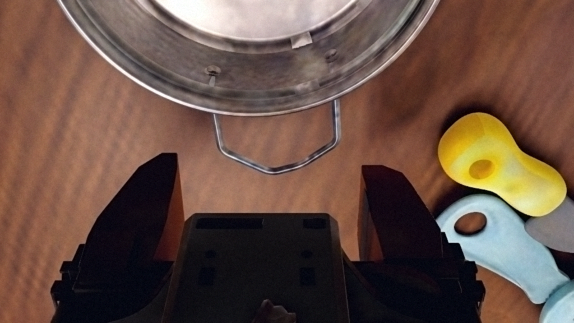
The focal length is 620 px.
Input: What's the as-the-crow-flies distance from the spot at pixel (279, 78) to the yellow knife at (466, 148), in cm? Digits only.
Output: 6
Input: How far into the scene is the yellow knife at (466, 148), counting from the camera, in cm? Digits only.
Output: 19
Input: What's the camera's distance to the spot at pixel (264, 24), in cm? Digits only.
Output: 19
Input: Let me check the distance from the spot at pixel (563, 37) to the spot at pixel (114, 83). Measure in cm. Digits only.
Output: 14
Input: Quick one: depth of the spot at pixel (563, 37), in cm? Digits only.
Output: 19
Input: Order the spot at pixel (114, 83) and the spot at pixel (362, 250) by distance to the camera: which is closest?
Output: spot at pixel (362, 250)
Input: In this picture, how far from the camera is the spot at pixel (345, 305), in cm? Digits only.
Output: 10
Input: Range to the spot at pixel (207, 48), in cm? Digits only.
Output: 19
